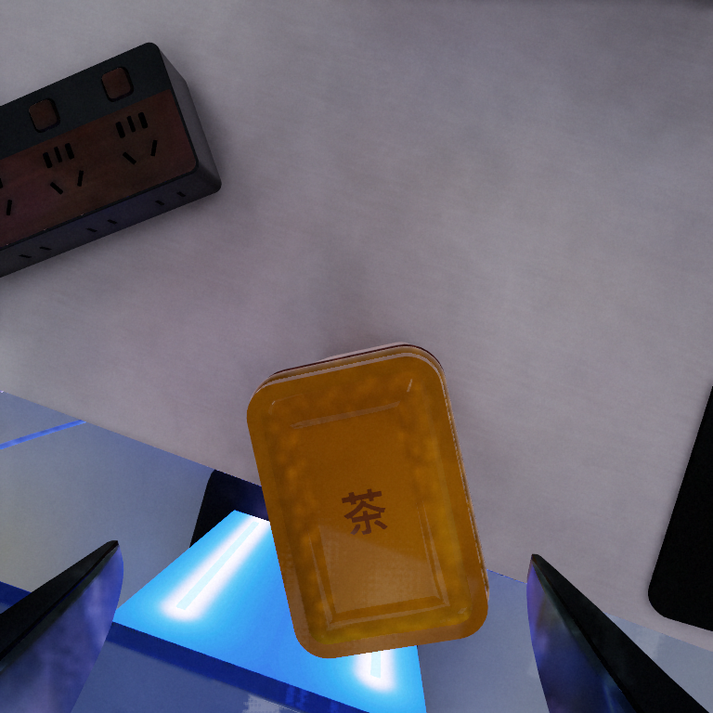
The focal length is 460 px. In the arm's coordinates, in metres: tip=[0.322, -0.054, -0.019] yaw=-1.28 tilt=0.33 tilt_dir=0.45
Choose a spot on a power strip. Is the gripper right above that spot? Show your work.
Power strip: at (116, 119)
Spot straight below the gripper: (338, 520)
Gap right in the picture ≈ -0.127 m
Gap up in the picture ≈ 0.157 m
Picture right, in the arm's axes = (cos(yaw), sin(yaw)) = (cos(-1.28), sin(-1.28)) = (0.287, -0.958)
Picture up, in the arm's axes = (-sin(yaw), cos(yaw)) = (0.958, 0.287)
Move = gap right * picture right + gap up * picture up = -0.127 * (0.287, -0.958) + 0.157 * (0.958, 0.287) = (0.114, 0.167) m
Goal = tip + move = (0.322, -0.054) + (0.114, 0.167) = (0.436, 0.113) m
Distance to move = sqrt(0.114^2 + 0.167^2) = 0.202 m
Lined up (within 0.02 m)? 0.202 >= 0.02, so no
